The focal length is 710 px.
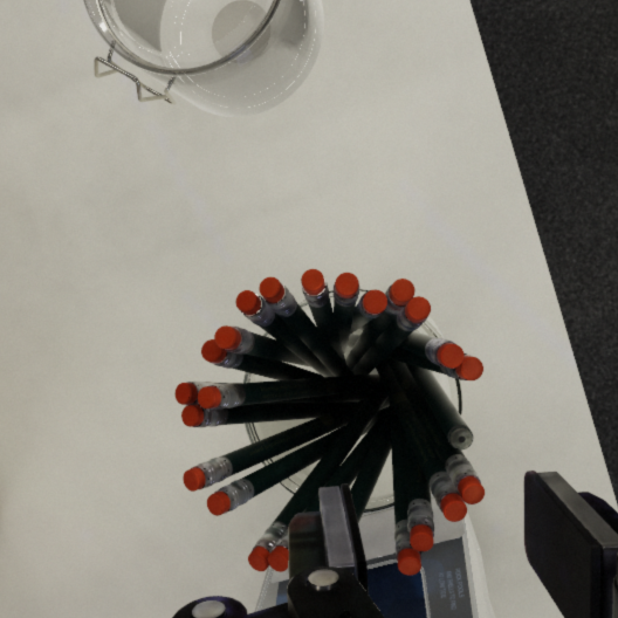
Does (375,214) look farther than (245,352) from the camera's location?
Yes

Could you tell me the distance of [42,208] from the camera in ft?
1.39

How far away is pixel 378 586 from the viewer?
1.122ft

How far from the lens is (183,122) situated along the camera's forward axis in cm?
40.4

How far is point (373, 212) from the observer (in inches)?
15.14

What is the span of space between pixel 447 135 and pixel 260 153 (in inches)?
4.04

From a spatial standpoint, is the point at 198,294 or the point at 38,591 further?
the point at 38,591

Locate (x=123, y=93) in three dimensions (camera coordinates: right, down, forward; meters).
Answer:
(-0.107, -0.125, 0.411)

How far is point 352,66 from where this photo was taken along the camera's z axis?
383 mm

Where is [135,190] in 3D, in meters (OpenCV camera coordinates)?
(-0.101, -0.069, 0.412)

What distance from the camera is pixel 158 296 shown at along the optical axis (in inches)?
16.22

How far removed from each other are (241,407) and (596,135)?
96.2cm

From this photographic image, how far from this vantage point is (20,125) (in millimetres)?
425

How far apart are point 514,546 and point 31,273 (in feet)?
1.05

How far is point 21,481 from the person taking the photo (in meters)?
0.44

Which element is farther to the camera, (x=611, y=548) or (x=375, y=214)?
(x=375, y=214)

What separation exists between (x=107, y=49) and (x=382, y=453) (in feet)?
0.95
